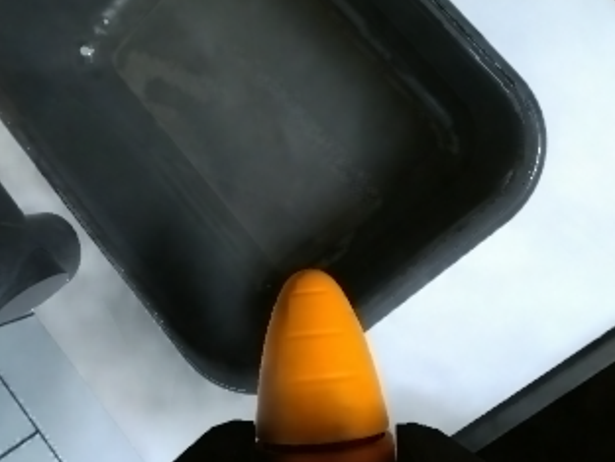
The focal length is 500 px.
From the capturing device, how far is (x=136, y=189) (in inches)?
10.13

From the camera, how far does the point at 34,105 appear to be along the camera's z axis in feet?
0.792

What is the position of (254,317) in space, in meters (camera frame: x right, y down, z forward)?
(-0.027, 0.041, 0.256)

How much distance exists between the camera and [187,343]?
224 millimetres

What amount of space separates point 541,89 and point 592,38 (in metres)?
0.024

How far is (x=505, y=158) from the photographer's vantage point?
0.194 metres

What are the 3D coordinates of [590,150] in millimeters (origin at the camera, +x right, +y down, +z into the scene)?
(102, -30, 183)

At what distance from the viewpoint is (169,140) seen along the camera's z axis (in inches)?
11.12

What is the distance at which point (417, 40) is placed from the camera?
0.219 meters

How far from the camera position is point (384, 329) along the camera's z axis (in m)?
0.209

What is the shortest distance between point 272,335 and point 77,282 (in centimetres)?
14.2

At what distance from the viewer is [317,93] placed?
26.0cm

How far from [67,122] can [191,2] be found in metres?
0.093
